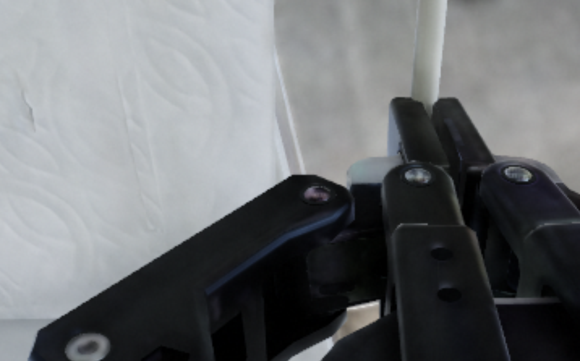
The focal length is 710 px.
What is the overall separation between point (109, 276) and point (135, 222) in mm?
25

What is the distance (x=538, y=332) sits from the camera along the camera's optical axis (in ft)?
0.304

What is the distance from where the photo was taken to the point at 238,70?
0.220 m

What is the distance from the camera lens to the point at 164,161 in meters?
0.235

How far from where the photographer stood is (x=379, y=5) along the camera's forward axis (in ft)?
1.262

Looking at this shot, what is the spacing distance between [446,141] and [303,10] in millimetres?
251

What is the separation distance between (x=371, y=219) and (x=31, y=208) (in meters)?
0.158

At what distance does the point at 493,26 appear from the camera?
394 millimetres

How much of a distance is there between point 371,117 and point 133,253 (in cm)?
20.3

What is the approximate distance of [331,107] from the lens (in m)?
0.412

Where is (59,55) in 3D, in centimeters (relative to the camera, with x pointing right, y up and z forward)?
(-7.1, 3.8, 21.6)

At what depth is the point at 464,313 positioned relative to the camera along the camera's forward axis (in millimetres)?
84

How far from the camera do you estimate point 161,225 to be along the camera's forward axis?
0.812 feet

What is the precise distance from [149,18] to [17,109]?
5.3 cm

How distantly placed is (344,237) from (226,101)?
0.379ft

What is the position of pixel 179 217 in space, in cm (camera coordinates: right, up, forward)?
(-3.8, -1.3, 24.5)

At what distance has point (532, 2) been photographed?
389mm

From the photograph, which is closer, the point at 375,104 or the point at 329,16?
the point at 329,16

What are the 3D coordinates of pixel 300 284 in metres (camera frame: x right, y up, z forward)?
(0.002, -0.017, 0.121)
